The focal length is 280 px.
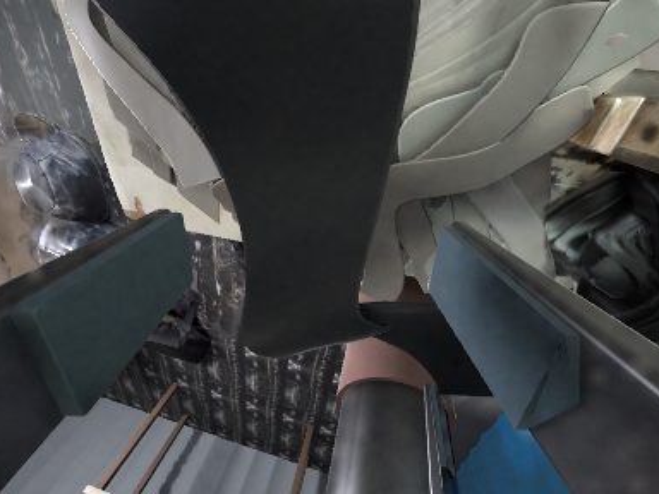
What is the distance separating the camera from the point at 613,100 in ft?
0.69

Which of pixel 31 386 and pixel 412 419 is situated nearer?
pixel 31 386

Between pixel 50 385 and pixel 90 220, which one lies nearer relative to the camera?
pixel 50 385

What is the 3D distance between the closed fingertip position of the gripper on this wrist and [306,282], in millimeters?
43

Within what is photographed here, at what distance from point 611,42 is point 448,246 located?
246mm

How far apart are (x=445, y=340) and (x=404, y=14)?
13.1cm

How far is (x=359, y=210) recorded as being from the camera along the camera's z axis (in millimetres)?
93

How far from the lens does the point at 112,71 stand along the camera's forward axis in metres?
0.25

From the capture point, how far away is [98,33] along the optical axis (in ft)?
0.77

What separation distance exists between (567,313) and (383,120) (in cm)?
5.5

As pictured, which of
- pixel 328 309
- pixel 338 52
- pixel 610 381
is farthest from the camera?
pixel 328 309

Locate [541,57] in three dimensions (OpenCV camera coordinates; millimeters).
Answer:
(140, -125, 188)

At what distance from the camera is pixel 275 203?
0.307 feet

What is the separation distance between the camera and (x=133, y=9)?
0.06 m

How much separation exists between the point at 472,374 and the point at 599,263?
0.20 meters

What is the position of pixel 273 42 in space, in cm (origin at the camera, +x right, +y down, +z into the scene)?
(-1.2, -4.3, 5.8)

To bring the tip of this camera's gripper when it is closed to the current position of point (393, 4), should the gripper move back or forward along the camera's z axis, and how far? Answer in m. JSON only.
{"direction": "back", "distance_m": 0.029}

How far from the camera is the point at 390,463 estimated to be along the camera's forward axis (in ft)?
1.00

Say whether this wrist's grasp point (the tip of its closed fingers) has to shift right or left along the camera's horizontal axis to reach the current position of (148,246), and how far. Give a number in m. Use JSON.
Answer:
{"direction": "left", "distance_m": 0.034}

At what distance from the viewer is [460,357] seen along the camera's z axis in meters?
0.15

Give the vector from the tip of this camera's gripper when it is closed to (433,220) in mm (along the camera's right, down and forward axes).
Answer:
(108, -28, 199)

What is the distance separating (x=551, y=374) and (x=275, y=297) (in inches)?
4.11

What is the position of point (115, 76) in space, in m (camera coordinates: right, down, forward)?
(-0.199, -0.158, 0.251)

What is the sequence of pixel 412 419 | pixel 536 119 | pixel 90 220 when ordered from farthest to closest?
1. pixel 90 220
2. pixel 412 419
3. pixel 536 119

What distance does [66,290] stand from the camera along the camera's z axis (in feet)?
0.13

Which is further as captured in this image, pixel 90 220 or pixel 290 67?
pixel 90 220

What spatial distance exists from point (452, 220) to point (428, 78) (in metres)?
0.14
